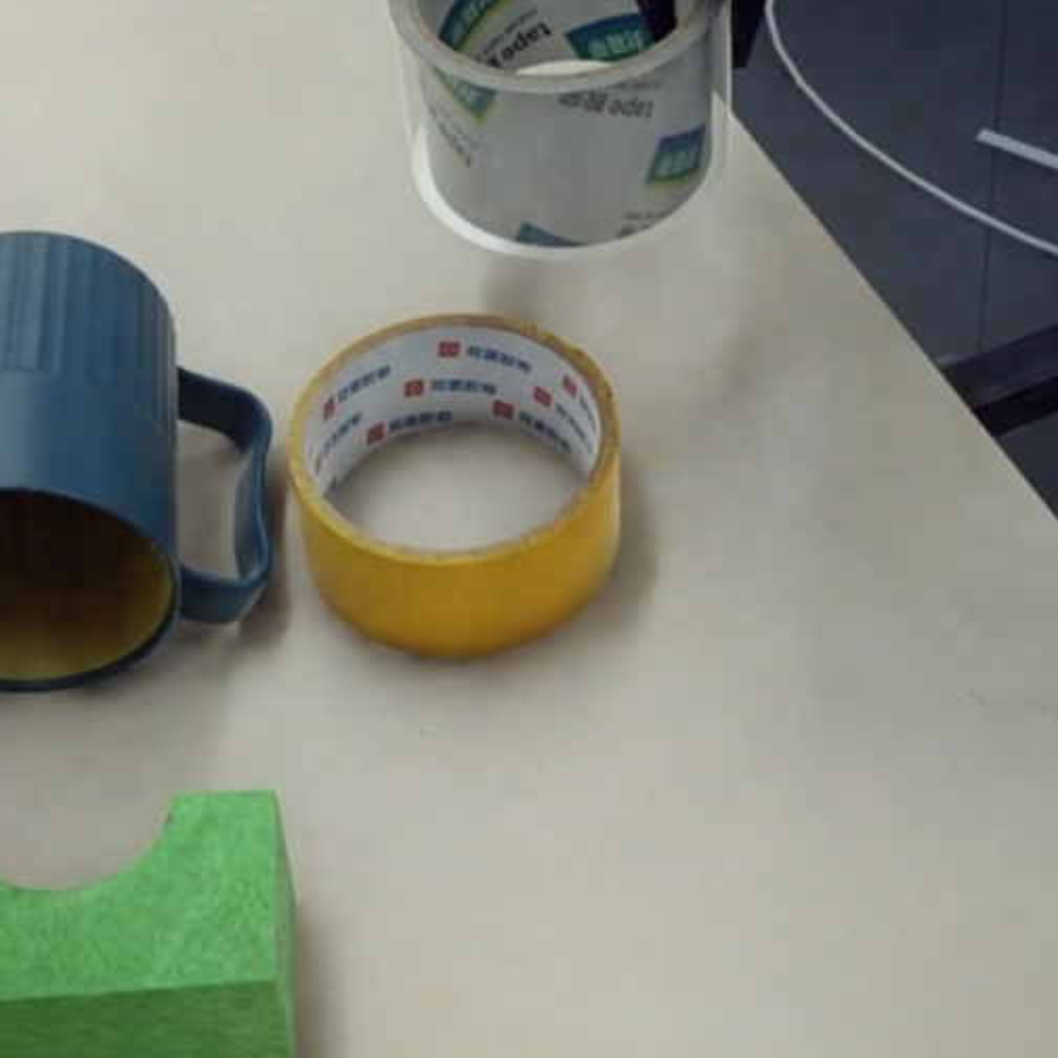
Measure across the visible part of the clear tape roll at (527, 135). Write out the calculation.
True size ≈ 8.8 cm
Opposite edges: (397, 69), (729, 69)
Size in pixels = 729 - 397 = 332 px
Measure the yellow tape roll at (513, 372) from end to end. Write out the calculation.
True size ≈ 9.5 cm
Opposite edges: (453, 313), (453, 657)
Size in pixels = 657 - 313 = 344 px
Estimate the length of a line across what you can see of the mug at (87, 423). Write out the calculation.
True size ≈ 11.8 cm
Opposite edges: (38, 692), (118, 254)
Size in pixels = √((118 - 38)² + (692 - 254)²) = 445 px
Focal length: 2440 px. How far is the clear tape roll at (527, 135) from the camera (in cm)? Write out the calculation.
Distance from the camera = focal length × true size / size in pixels = 2440 × 8.8 / 332 = 64.7 cm
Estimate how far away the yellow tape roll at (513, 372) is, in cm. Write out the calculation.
Distance from the camera = focal length × true size / size in pixels = 2440 × 9.5 / 344 = 67.4 cm
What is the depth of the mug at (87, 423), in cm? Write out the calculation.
Distance from the camera = focal length × true size / size in pixels = 2440 × 11.8 / 445 = 64.7 cm
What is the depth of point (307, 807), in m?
0.615
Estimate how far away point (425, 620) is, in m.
0.629
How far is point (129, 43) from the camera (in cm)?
81.2
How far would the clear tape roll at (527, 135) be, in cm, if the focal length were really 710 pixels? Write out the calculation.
Distance from the camera = focal length × true size / size in pixels = 710 × 8.8 / 332 = 18.8 cm
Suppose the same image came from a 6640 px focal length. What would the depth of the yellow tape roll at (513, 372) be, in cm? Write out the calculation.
Distance from the camera = focal length × true size / size in pixels = 6640 × 9.5 / 344 = 183.4 cm
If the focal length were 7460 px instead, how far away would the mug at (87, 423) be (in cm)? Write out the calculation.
Distance from the camera = focal length × true size / size in pixels = 7460 × 11.8 / 445 = 197.8 cm
